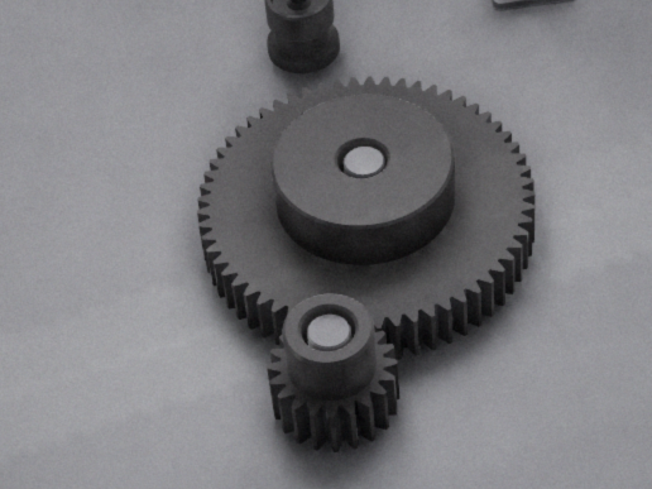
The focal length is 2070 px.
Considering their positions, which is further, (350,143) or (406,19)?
(406,19)

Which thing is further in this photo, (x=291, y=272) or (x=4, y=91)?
(x=4, y=91)

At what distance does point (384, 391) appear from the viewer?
0.355 metres

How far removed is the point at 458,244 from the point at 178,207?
0.058 metres

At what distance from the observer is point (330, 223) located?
368 millimetres

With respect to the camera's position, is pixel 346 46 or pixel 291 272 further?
pixel 346 46

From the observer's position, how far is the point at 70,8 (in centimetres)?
43.9

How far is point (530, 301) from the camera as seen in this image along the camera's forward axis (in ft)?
1.243

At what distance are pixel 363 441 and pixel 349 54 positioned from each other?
0.096 metres

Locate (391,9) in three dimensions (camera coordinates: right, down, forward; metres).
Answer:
(0.014, -0.049, 0.432)

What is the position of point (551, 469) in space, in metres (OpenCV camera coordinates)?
(0.039, 0.038, 0.355)

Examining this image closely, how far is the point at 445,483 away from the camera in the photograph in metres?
0.354

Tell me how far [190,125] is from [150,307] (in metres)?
0.047

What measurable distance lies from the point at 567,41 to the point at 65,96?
10.3 cm

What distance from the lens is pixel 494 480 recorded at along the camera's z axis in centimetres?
35.4

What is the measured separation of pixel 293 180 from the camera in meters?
0.375

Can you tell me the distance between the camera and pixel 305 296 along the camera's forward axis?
14.58 inches
